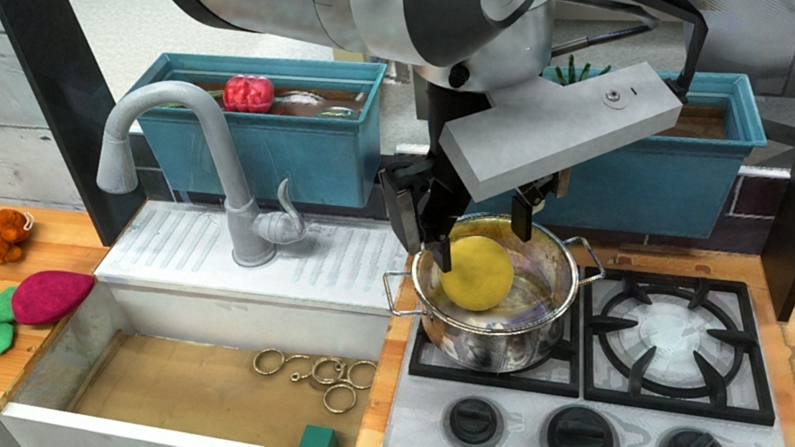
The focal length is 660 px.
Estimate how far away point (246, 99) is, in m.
0.650
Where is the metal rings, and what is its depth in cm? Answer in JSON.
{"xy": [321, 381], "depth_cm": 67.7}
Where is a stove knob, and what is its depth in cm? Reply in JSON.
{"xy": [479, 419], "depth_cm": 50.3}
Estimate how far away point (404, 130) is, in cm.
182.9
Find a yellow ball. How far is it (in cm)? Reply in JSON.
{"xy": [466, 282], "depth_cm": 53.5}
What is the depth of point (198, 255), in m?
0.707
